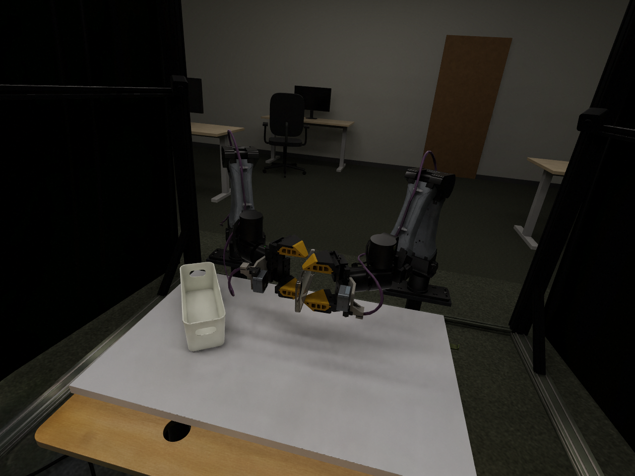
Between the surface at (626, 250) and the surface at (355, 419), which is further from where the shot was taken? Reply in plain English.
Of the two, the surface at (355, 419) and the surface at (626, 250), the farther is the surface at (626, 250).

Order the long white plastic bin at (209, 329) and the surface at (30, 337) by distance to the camera: which is closest? Reply in plain English.
The long white plastic bin at (209, 329) and the surface at (30, 337) differ in depth, and the closer of them is the long white plastic bin at (209, 329).

camera to the surface at (178, 153) distance pls
Give it in meters. Round it. Reply in plain English.
The surface at (178, 153) appears at a camera distance of 1.9 metres.

depth of the surface at (617, 377)
Give it in meters. Round it. Reply in plain English.
The surface at (617, 377) sits 1.4 metres from the camera.

